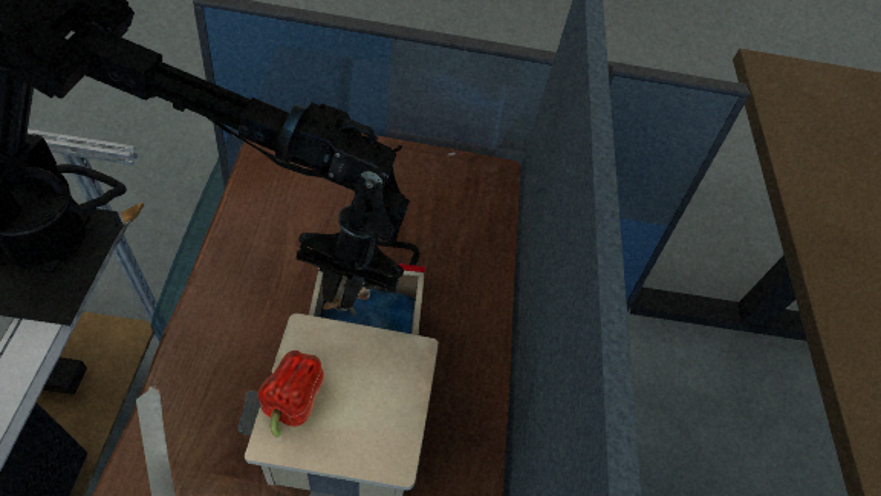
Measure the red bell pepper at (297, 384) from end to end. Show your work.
Real size: about 6.7 cm
Edge pixels: (270, 419), (319, 358)
Size in pixels = sqrt((319 - 270)^2 + (419 - 358)^2) = 78 px
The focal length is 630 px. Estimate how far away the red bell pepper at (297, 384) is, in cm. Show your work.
Depth = focal length * real size / size in pixels = 630 * 6.7 / 78 = 54.1 cm
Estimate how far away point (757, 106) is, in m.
1.071
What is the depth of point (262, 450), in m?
0.551
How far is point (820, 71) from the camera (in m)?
1.155
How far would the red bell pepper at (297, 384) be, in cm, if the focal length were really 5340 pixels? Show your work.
Depth = focal length * real size / size in pixels = 5340 * 6.7 / 78 = 458.7 cm
